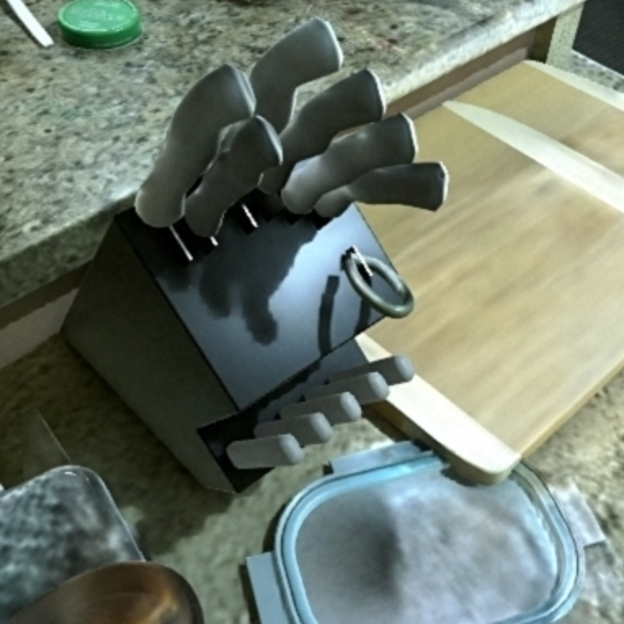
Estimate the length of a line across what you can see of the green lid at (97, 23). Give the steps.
Physical size: about 6.9 cm
Endpoints: (59, 23), (141, 23)
Size in the image = 141 - 59 = 82 px
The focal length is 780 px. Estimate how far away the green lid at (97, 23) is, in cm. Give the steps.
Distance = focal length * physical size / size in the image = 780 * 6.9 / 82 = 65.6 cm
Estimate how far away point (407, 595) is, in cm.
49.0
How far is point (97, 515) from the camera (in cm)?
41.7
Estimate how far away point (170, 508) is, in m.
0.524
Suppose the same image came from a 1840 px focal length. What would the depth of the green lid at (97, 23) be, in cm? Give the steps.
Distance = focal length * physical size / size in the image = 1840 * 6.9 / 82 = 154.8 cm
